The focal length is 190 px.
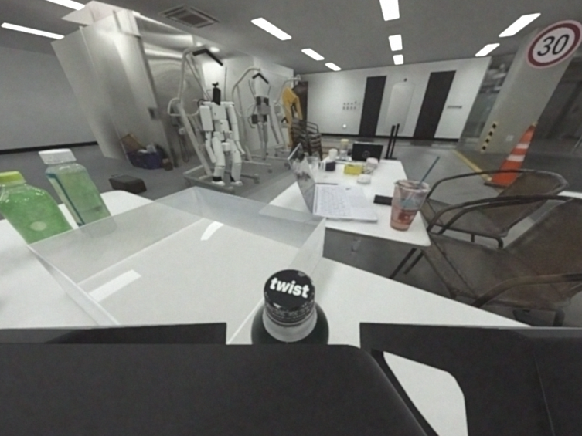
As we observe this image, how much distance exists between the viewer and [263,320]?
0.474 feet

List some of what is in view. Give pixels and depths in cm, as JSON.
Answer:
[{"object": "laptop", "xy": [342, 205], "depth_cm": 77.2}, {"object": "green bottle", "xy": [81, 197], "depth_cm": 38.2}, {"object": "iced tea", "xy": [411, 204], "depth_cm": 56.2}, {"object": "chair", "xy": [553, 268], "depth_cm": 76.5}, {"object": "black rectangular panel", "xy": [359, 150], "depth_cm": 149.4}]

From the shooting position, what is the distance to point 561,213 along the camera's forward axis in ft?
2.611

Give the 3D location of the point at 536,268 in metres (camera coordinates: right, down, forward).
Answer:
(1.090, 0.228, 0.820)

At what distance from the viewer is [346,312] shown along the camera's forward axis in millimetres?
258

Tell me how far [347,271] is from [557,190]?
4.404 feet

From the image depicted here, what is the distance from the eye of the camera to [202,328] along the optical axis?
74 millimetres

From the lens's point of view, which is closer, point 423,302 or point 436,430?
point 436,430

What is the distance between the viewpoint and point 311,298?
0.126m

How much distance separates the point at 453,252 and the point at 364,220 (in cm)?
63.2

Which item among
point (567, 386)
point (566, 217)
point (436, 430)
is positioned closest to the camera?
point (567, 386)

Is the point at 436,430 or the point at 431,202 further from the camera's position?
the point at 431,202

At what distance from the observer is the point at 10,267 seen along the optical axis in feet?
1.137

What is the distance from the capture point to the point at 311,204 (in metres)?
0.736

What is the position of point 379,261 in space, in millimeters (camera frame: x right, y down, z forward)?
(700, 355, 1472)

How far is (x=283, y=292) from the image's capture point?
13.0 centimetres

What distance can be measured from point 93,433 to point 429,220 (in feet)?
4.922

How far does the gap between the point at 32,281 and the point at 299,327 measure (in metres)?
0.471
